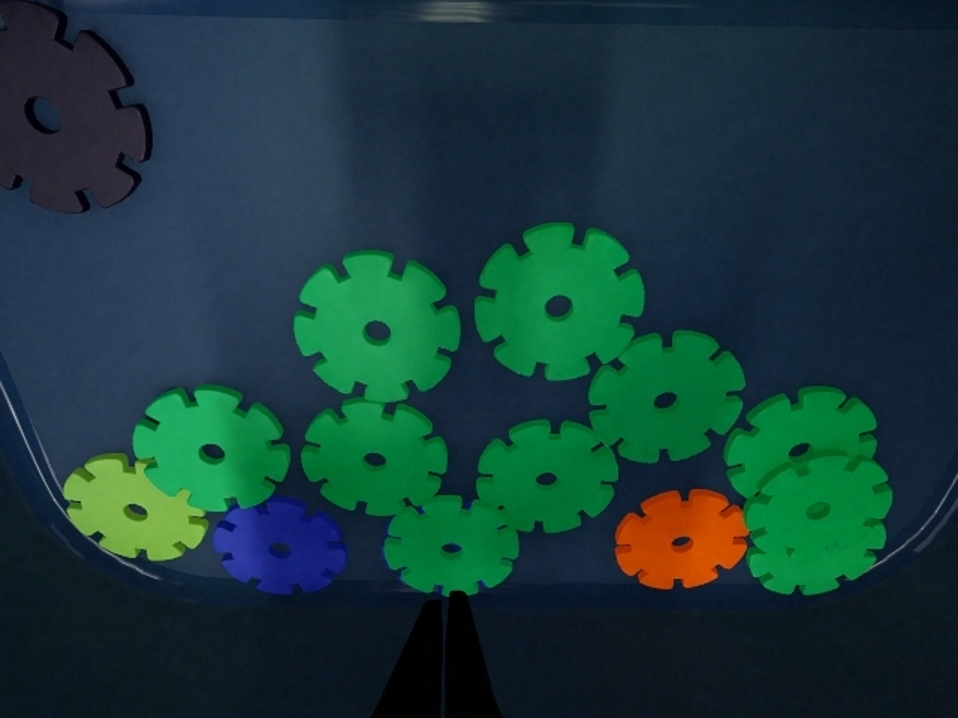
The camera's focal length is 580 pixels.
Input: I'd like the distance from the camera to the green snowflake block at column 342, row 368. Measure in m.
Output: 0.119 metres
Input: Estimate the distance that separates the yellow green block at column 96, row 509 and the green block at column 521, row 509. Measure in m.
Output: 0.101 metres
Input: What's the actual width across the green block at column 521, row 509? Measure in m.
Output: 0.029 metres
Input: Give an estimate of the distance between the orange block at column 675, row 561 and the green snowflake block at column 342, row 368. Measure in m.
Output: 0.097 metres
Input: For this image, determine the depth of the blue block at column 321, row 530. Measure in m.
Output: 0.142 metres
Input: I'd like the distance from the camera to the orange block at column 675, row 561. Measure in m.
Output: 0.147 metres
